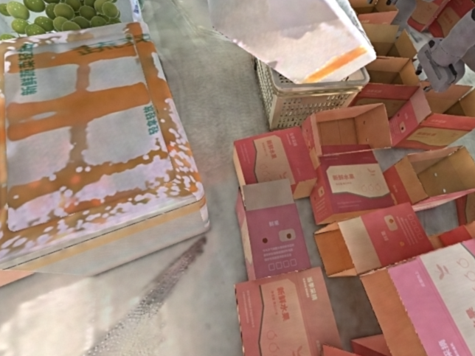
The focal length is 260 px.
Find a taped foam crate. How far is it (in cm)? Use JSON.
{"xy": [80, 104], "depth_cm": 68.0}
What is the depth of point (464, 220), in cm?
111.7
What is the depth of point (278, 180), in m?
0.85
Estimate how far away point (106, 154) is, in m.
0.63
